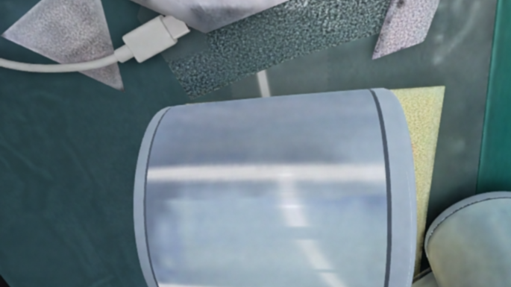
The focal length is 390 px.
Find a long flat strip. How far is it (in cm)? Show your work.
Location: (407, 30)
Endpoints: (388, 6), (431, 20)
Apparent size = √((431 - 388)² + (20 - 6)²) = 45 px
True size ≈ 1.7 cm
Depth = focal length · true size / apparent size = 390 · 1.7 / 45 = 14.7 cm
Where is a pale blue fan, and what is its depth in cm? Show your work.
Location: (262, 203)
Endpoints: (139, 259), (416, 238)
Apparent size = √((416 - 139)² + (259 - 238)²) = 278 px
True size ≈ 5.8 cm
Depth = focal length · true size / apparent size = 390 · 5.8 / 278 = 8.1 cm
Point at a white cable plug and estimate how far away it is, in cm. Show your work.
Location: (139, 47)
Endpoints: (116, 58), (181, 21)
Apparent size = √((181 - 116)² + (58 - 21)²) = 75 px
True size ≈ 2.9 cm
Depth = focal length · true size / apparent size = 390 · 2.9 / 75 = 15.1 cm
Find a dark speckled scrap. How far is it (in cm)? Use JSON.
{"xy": [215, 62], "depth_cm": 15.4}
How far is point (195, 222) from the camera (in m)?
0.081
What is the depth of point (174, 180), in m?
0.083
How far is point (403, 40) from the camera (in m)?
0.149
